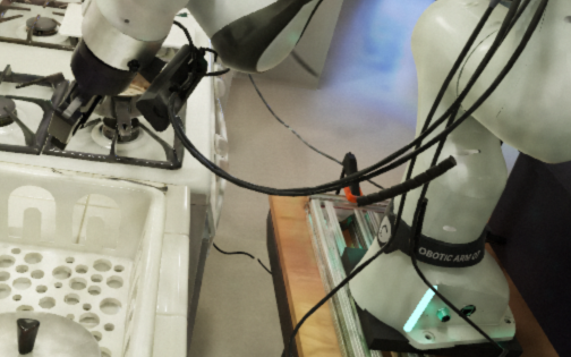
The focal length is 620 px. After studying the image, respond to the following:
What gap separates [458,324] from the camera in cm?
82.9

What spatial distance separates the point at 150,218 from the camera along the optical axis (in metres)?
0.725

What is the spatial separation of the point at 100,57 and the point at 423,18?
367mm

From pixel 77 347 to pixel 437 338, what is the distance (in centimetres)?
44.4

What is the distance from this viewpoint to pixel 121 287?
2.477ft

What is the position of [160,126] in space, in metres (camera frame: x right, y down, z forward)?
(-0.138, -0.056, 0.669)

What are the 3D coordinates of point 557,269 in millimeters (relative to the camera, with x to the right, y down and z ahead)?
(391, 133, 950)

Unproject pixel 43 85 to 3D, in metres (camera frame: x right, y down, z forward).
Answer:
(-0.467, -0.178, 1.159)

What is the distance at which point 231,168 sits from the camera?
107.66 inches

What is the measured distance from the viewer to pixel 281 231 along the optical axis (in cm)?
101.6

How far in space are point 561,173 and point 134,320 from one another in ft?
2.231

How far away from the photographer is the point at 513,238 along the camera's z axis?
106.2 cm

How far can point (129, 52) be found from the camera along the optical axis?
25.44 inches

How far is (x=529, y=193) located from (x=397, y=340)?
0.387 metres

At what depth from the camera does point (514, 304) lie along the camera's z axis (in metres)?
1.007

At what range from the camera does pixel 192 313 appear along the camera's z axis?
117.3 cm

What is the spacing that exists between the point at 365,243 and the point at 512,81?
1.404 ft
